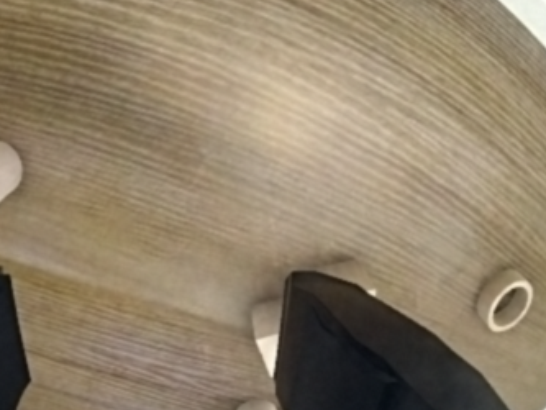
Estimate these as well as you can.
is pixel x=240, y=238 behind the light wooden ring at x=504, y=279 depth-wise
No
What depth does the camera see pixel x=236, y=17 at? Use m.
The range from the camera to pixel x=236, y=17 is 0.157 m.
Please tell me whether pixel x=343, y=359 or pixel x=351, y=264 is farther from the camera.
Of pixel x=343, y=359 and pixel x=351, y=264, the one farther from the camera is pixel x=351, y=264.
Report the point-to-point distance between the light wooden ring at x=504, y=279 and pixel x=292, y=171. Use m.
Measured point to point, the light wooden ring at x=504, y=279 and pixel x=292, y=171 are 0.161 m apart.
Need to know the nearer one: pixel x=191, y=294 or pixel x=225, y=91.
Weighing pixel x=191, y=294 against pixel x=225, y=91 for camera distance, the nearer is pixel x=225, y=91.
Say the depth of pixel x=292, y=171. Use m.
Pixel x=292, y=171 lies at roughly 0.187 m from the camera.
